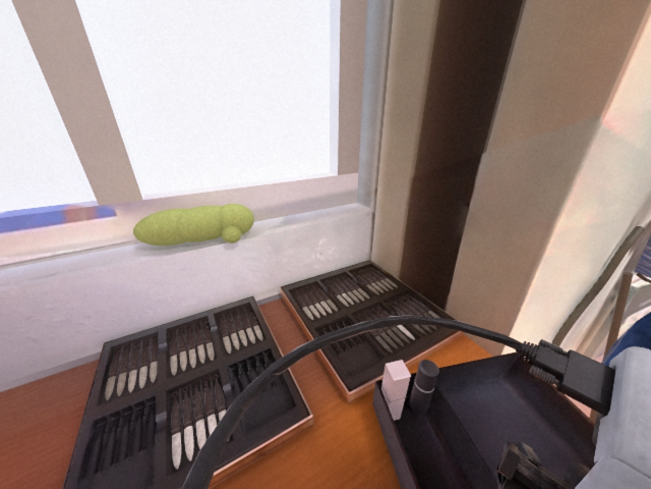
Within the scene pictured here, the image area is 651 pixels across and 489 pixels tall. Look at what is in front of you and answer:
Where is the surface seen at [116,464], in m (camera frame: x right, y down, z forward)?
(-0.207, 0.217, 0.251)

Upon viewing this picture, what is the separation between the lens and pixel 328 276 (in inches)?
20.75

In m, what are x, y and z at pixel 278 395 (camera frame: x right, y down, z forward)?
(-0.058, 0.186, 0.313)

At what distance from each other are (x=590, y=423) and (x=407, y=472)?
0.195m

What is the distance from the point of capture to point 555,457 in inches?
10.29

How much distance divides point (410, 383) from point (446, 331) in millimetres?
125

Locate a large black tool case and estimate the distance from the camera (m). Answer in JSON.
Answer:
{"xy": [107, 433], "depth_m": 0.274}

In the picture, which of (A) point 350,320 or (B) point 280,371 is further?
(A) point 350,320

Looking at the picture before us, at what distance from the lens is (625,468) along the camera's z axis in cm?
8.9

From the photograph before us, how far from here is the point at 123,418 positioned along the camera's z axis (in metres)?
0.291

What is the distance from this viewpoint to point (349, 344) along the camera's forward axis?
1.252 feet

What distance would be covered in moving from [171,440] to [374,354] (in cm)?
25.9

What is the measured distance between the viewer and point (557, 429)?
0.285 m

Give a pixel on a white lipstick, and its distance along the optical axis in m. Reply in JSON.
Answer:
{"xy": [392, 385], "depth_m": 0.261}

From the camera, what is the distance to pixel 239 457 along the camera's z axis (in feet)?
0.814

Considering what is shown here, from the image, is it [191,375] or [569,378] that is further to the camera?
[191,375]

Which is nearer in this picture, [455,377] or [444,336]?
[455,377]

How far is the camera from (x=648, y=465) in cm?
8.8

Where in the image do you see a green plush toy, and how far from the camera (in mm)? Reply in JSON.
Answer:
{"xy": [211, 223], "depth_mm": 395}
